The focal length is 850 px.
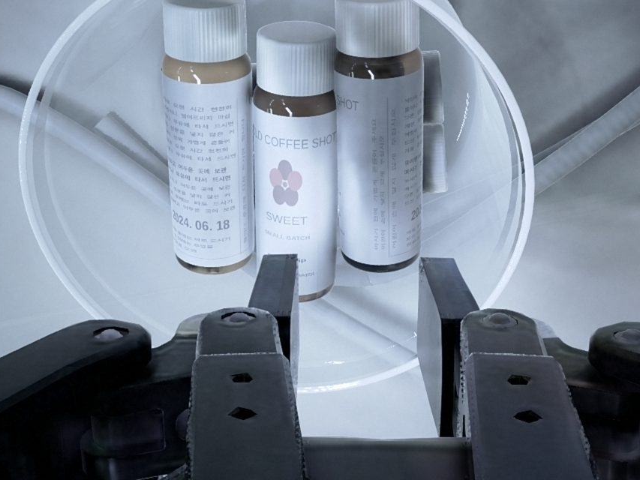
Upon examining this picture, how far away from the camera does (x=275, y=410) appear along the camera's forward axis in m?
0.09

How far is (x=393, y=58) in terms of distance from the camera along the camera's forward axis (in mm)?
210

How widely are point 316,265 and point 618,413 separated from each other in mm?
131

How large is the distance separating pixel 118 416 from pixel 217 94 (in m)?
0.12

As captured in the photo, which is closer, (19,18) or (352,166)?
(352,166)

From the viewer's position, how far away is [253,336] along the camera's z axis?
12.0cm

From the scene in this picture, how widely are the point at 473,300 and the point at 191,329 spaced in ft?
0.16

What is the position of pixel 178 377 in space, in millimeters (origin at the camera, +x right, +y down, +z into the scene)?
(-20, 20, 121)

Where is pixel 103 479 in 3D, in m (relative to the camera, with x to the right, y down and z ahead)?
(-0.031, 0.035, 0.122)

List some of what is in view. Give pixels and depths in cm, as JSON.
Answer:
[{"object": "small bottle", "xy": [380, 150], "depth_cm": 22.0}]

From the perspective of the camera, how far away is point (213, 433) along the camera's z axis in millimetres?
85

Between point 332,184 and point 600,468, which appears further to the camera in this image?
point 332,184

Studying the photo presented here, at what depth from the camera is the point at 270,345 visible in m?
0.12

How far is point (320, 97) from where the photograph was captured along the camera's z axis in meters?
0.22

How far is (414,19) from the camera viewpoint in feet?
0.69

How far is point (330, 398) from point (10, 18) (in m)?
0.18

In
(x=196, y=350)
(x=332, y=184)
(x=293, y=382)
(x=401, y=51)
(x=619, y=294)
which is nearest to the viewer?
(x=196, y=350)

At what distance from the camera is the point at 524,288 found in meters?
0.29
